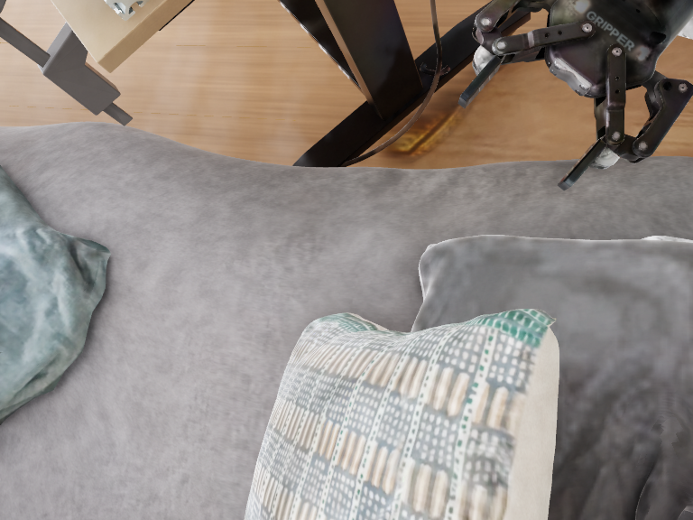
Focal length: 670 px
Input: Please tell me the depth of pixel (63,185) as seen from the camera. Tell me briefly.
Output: Along the camera's viewing axis, pixel (63,185) is 1.016 meters out.
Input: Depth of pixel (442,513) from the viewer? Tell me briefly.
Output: Measured from the camera, pixel (442,513) is 0.420 meters away.
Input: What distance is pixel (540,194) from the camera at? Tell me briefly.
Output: Relative to the camera, pixel (540,194) sits at a depth of 0.866 meters.
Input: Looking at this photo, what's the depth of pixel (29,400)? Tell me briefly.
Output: Pixel (29,400) appears at a camera distance of 0.931 meters.
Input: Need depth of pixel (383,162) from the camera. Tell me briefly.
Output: Looking through the camera, pixel (383,162) is about 1.403 meters away.
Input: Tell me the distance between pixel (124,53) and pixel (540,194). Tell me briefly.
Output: The estimated distance from pixel (540,194) to pixel (124,53) is 0.533 meters.
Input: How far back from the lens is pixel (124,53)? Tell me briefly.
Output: Pixel (124,53) has a depth from the camera of 0.741 meters.
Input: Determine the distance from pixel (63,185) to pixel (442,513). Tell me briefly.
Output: Straight-line distance, pixel (63,185) to pixel (442,513): 0.819 meters.
